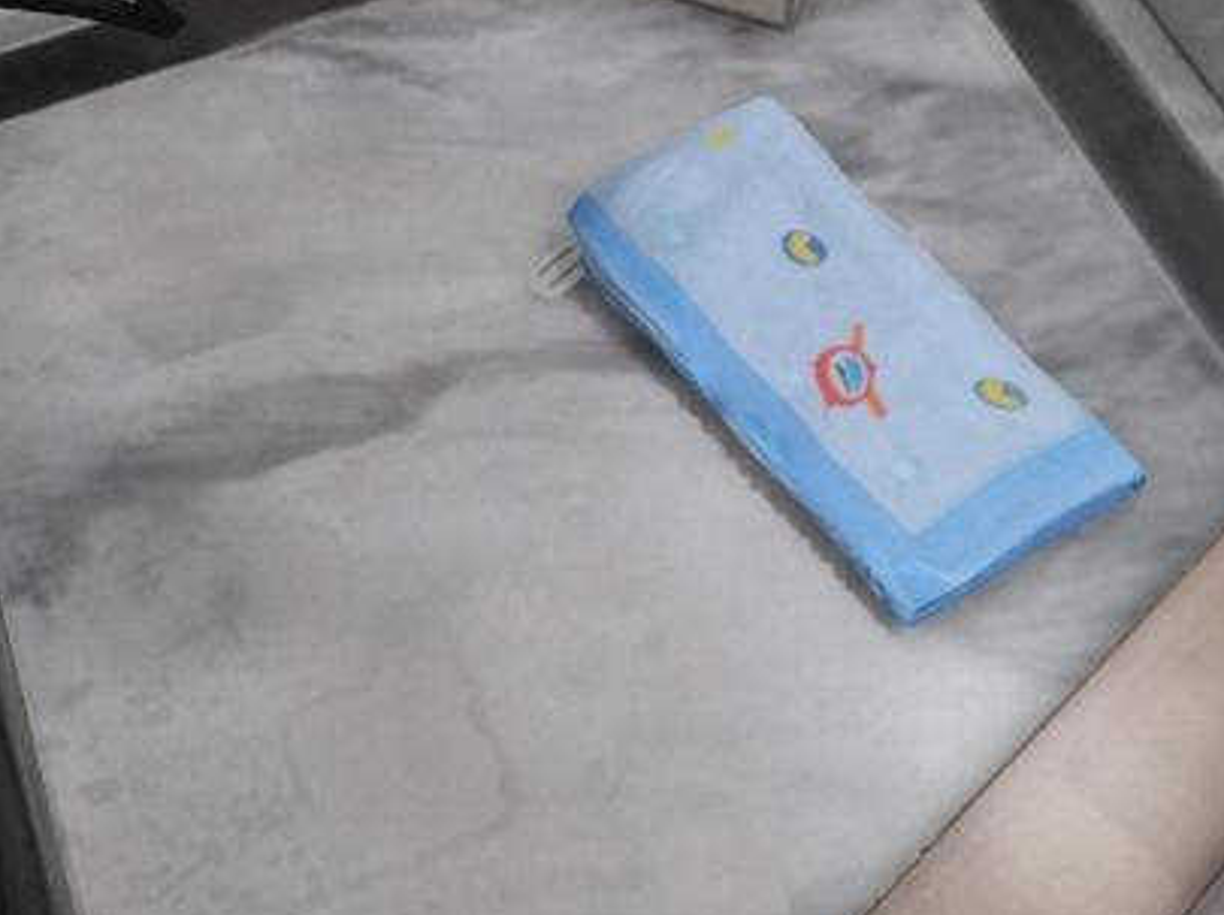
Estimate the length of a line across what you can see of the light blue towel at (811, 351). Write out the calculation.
Actual size ~ 25.3 cm
Opposite edges: (621, 163), (1021, 559)
Size in pixels = sqrt((1021 - 621)**2 + (559 - 163)**2) = 563 px
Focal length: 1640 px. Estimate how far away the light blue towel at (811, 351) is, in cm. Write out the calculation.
Depth = focal length * actual size / size in pixels = 1640 * 25.3 / 563 = 73.7 cm
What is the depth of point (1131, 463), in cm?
69.0
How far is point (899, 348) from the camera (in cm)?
71.9
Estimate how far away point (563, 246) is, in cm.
77.7
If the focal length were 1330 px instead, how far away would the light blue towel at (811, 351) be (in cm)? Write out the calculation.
Depth = focal length * actual size / size in pixels = 1330 * 25.3 / 563 = 59.8 cm
